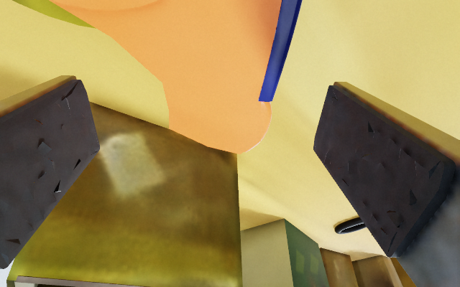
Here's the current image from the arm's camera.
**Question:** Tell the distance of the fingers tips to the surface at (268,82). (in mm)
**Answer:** 24 millimeters

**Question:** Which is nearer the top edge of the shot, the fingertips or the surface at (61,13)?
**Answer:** the surface at (61,13)

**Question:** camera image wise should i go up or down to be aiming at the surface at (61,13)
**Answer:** up

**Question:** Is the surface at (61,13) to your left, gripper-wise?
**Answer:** yes

